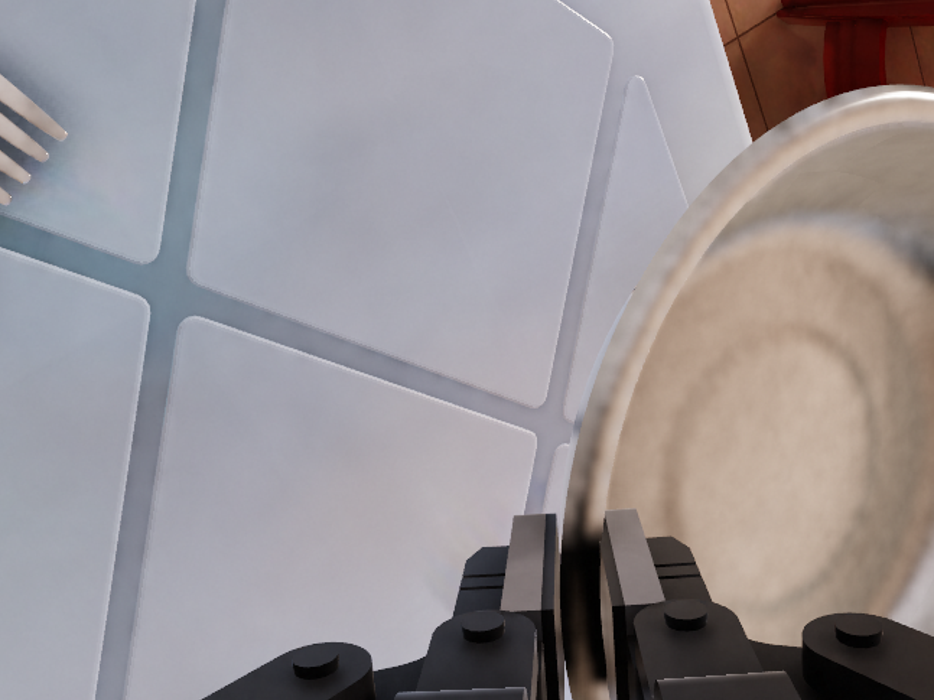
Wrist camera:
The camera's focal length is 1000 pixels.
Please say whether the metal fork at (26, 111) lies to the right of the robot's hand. no
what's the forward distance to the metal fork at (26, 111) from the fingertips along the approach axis roughly 0.05 meters
